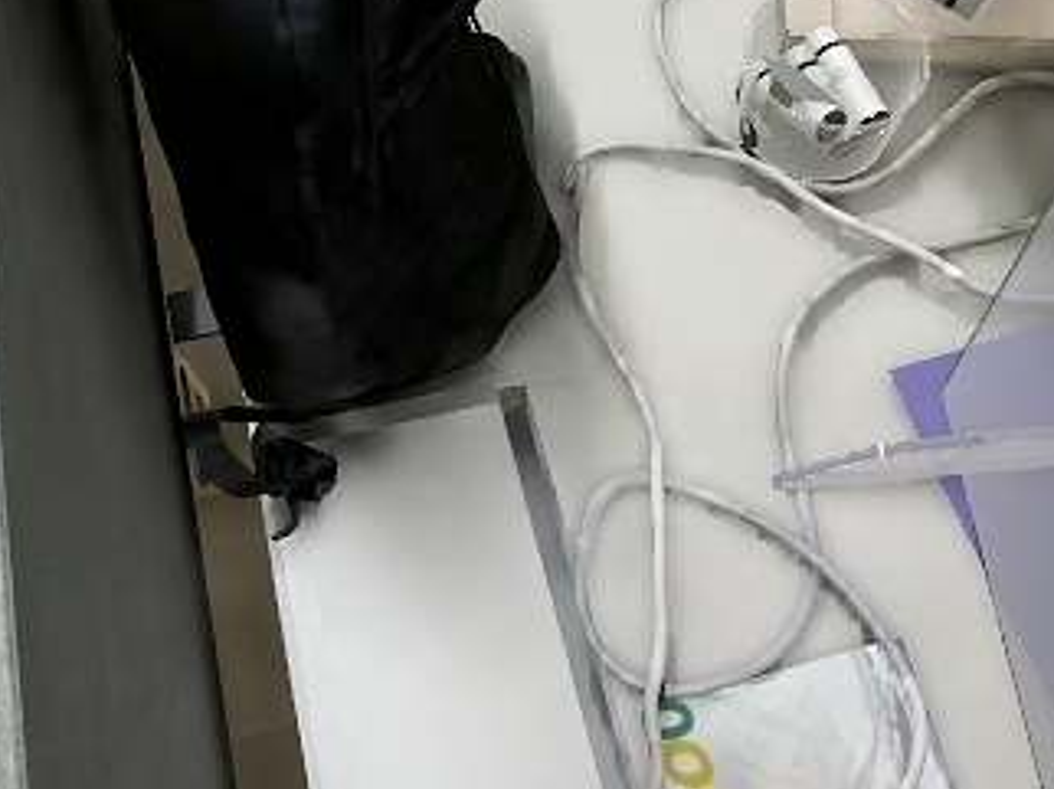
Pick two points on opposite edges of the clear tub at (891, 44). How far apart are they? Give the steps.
Real size ~ 11.2 cm
Opposite edges: (743, 81), (926, 81)
Size in pixels = 926 - 743 = 183 px
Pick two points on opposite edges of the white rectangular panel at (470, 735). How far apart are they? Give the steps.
Real size ~ 13.0 cm
Opposite edges: (347, 762), (582, 712)
Size in pixels = sqrt((582 - 347)**2 + (762 - 712)**2) = 240 px
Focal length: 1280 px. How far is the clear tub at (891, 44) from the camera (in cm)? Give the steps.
Distance = focal length * real size / size in pixels = 1280 * 11.2 / 183 = 78.3 cm
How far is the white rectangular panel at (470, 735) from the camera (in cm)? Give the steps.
Distance = focal length * real size / size in pixels = 1280 * 13.0 / 240 = 69.3 cm
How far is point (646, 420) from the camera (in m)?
0.77
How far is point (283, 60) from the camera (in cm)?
49.0
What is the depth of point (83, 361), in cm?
52.1
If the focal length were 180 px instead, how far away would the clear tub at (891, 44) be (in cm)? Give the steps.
Distance = focal length * real size / size in pixels = 180 * 11.2 / 183 = 11.0 cm
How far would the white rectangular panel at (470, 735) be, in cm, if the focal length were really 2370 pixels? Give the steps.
Distance = focal length * real size / size in pixels = 2370 * 13.0 / 240 = 128.4 cm
